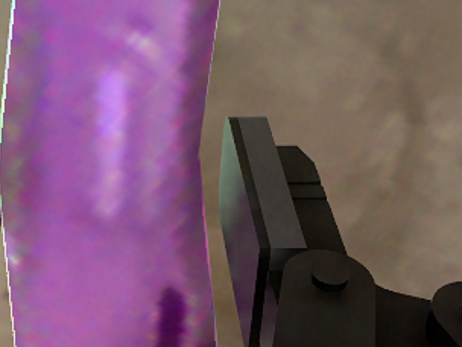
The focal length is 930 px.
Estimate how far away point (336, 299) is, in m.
0.120
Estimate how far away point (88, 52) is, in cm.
14.7
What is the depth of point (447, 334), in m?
0.115
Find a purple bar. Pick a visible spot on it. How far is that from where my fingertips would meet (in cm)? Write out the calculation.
Where the fingertips would meet: at (111, 177), depth: about 16.2 cm
Purple bar: at (91, 187), depth: about 16.0 cm
Forward = object depth - fingertip depth = 16.0 - 16.2 = -0.2 cm
Right of the fingertips: about -0.3 cm
Down from the fingertips: about 0.2 cm
Total distance = sqrt(forward^2 + right^2 + down^2) = sqrt((-0.2)^2 + (-0.3)^2 + 0.2^2) = 0.4 cm
